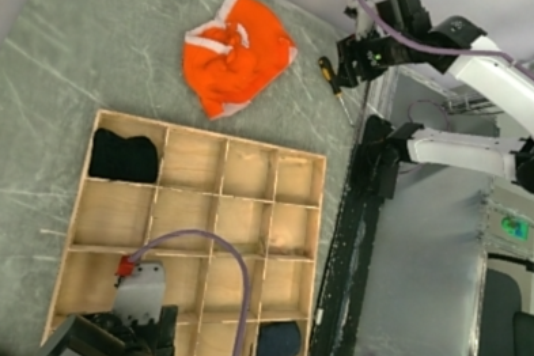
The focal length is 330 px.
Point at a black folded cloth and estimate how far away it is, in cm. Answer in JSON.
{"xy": [125, 162], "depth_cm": 54.2}
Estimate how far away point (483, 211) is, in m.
1.006
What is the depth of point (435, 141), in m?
0.630
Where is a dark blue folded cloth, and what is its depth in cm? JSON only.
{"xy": [271, 345], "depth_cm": 62.0}
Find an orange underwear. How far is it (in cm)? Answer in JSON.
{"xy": [246, 40], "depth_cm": 69.8}
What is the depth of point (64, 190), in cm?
53.8
